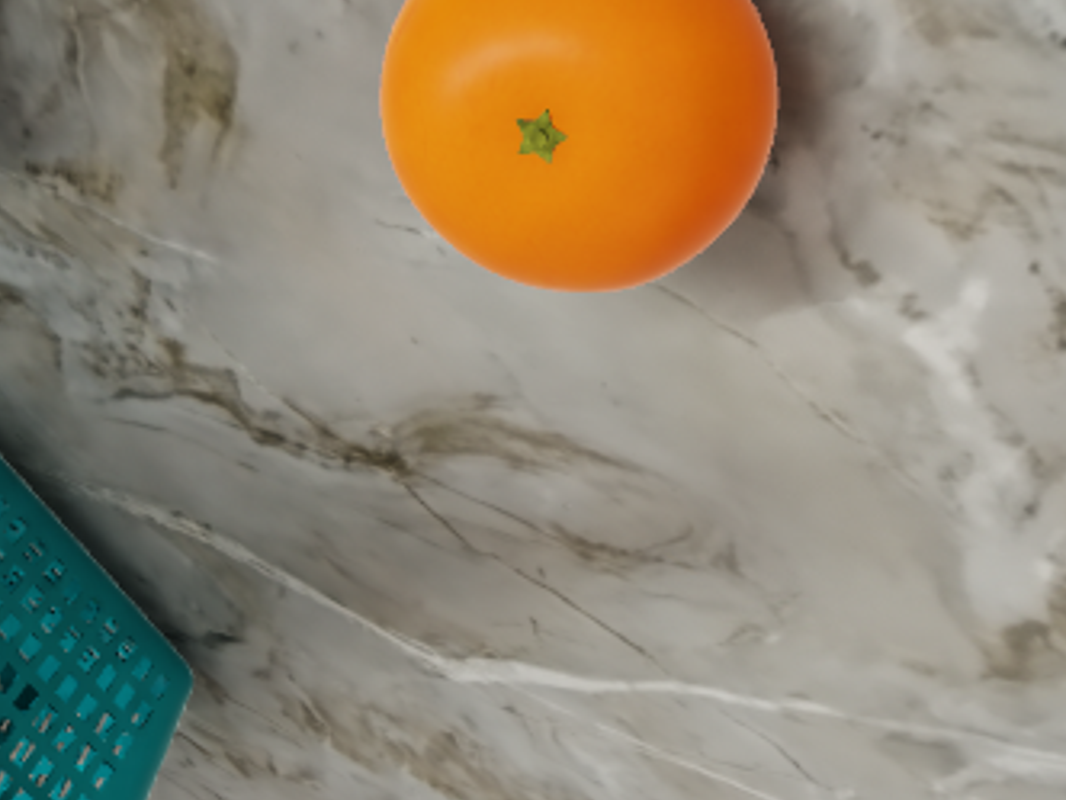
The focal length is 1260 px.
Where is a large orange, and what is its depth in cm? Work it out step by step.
Pixel: (595, 85)
Endpoints: (379, 97), (777, 97)
Apparent span = 777 - 379 = 398 px
Real span ≈ 7.1 cm
Depth = focal length * real span / apparent span = 1260 * 7.1 / 398 = 22.5 cm
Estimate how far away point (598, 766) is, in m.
0.442
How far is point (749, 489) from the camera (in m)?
0.326
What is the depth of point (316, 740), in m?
0.513
